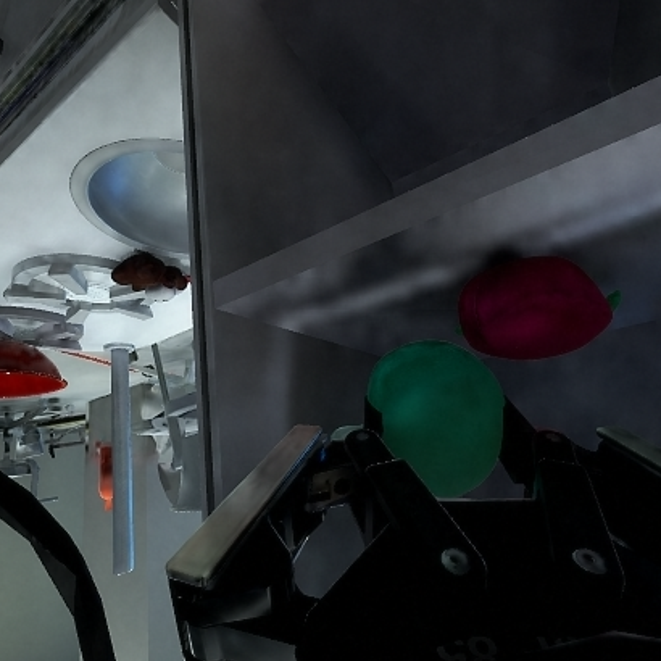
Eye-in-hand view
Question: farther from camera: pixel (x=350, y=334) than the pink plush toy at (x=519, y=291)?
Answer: yes

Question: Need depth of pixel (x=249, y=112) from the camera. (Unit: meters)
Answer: 0.22 m

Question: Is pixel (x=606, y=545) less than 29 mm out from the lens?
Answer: no

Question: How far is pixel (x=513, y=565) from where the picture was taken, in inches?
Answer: 3 in

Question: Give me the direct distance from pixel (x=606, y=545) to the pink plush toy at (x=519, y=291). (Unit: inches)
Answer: 3 in

